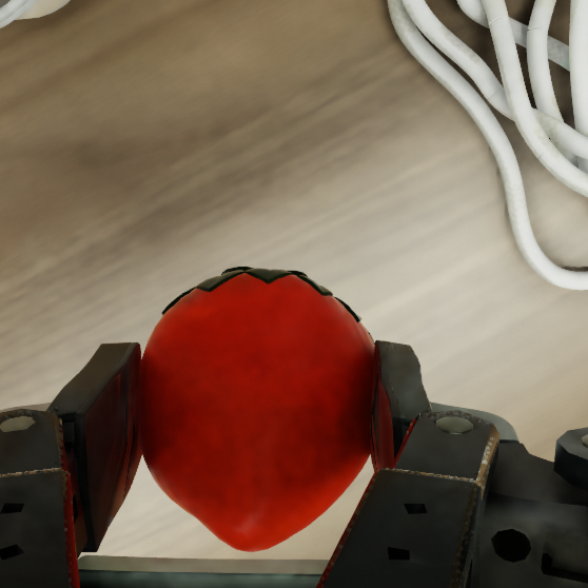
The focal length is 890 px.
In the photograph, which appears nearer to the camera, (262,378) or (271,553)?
(262,378)

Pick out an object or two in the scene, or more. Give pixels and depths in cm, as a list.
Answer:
- white rope (407, 0): 26.5 cm
- round red toy (278, 451): 14.5 cm

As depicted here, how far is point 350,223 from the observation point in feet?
0.972

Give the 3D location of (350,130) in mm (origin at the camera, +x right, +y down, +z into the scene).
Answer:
(18, -53, 289)

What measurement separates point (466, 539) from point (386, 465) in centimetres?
5.2

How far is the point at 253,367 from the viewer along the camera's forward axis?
0.146 meters

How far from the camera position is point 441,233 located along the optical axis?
11.65 inches

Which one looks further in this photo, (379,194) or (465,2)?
(379,194)

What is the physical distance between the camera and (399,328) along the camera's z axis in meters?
0.305

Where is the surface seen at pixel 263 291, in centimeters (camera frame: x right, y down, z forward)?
(-0.5, 0.0, 15.6)

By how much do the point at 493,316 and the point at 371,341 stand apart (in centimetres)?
14.6

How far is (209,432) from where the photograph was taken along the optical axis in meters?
0.145

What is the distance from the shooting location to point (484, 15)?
0.271 meters

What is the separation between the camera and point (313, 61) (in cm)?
28.4

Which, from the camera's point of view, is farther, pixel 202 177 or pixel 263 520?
pixel 202 177

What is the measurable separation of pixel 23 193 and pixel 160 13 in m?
0.074

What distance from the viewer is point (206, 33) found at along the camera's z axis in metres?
0.283

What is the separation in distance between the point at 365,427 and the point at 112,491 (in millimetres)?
44
